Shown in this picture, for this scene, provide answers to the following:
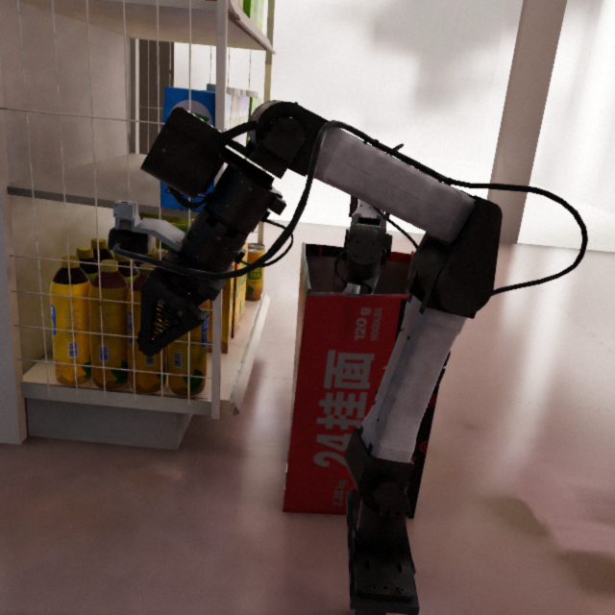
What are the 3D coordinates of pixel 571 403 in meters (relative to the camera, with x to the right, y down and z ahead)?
(0.690, 0.250, 1.575)

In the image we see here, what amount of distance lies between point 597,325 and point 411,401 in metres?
1.78

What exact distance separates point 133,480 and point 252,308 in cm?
66.9

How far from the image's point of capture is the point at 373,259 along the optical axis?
3.236ft

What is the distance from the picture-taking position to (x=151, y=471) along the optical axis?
3.716ft

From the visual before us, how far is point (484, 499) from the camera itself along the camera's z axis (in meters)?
1.14

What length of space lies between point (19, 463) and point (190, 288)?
74.2cm

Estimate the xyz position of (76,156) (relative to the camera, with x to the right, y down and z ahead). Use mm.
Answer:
(-516, -338, 1343)

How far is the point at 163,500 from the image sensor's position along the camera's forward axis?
1.06m

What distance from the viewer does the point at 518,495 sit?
116.5 centimetres

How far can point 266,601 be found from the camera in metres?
0.86

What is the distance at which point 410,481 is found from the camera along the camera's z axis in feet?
3.42

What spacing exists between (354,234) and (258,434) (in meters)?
0.49

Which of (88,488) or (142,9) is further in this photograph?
(88,488)

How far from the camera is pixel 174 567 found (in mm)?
910

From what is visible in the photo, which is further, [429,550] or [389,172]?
[429,550]
